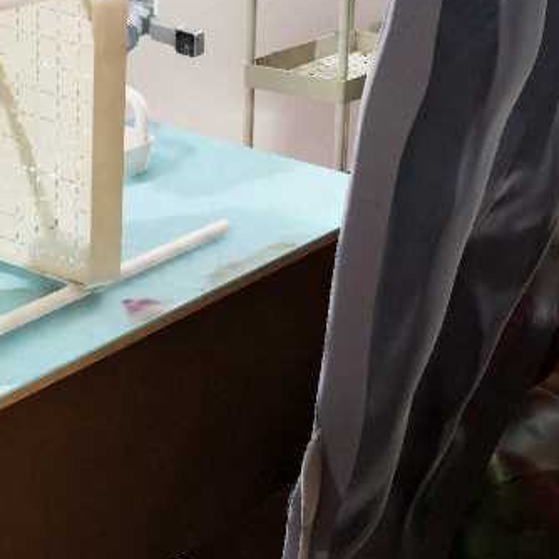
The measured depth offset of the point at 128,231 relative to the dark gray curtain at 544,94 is 1.2 ft.
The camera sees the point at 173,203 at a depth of 7.8 ft.
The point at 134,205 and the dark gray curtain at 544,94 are 2.3 ft apart.
